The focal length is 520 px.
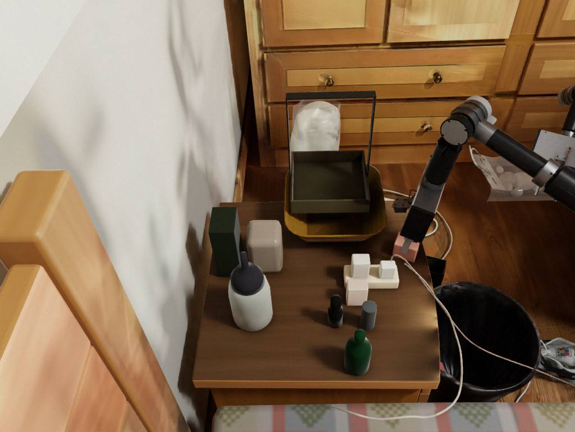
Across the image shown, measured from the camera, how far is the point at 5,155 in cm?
44.4

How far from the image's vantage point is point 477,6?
1.55 meters

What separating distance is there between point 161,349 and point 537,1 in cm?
145.8

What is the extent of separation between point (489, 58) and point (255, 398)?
1.30 metres

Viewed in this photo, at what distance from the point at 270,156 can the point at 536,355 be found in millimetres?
1186

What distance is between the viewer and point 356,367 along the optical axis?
0.92m

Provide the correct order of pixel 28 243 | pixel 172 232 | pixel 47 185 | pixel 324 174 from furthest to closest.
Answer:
pixel 324 174 → pixel 172 232 → pixel 47 185 → pixel 28 243

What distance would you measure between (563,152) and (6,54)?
4.536 feet

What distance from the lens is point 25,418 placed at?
1.232 ft

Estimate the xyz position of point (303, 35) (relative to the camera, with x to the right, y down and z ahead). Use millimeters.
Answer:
(50, -563, 1624)

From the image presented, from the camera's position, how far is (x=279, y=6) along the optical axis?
5.101ft

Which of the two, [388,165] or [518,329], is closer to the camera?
[518,329]

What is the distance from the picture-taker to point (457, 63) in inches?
66.57

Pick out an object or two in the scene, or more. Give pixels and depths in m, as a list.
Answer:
- dark tray [339,174]: 1.200 m
- white bottle [249,302]: 0.945 m
- small black bottle [336,318]: 0.986 m
- dark green box [228,220]: 1.021 m

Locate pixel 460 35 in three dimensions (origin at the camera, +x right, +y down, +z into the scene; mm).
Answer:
(541, -563, 1619)

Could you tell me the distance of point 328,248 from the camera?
1.15m

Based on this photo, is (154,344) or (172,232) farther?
(172,232)

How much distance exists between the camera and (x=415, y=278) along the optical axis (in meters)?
1.09
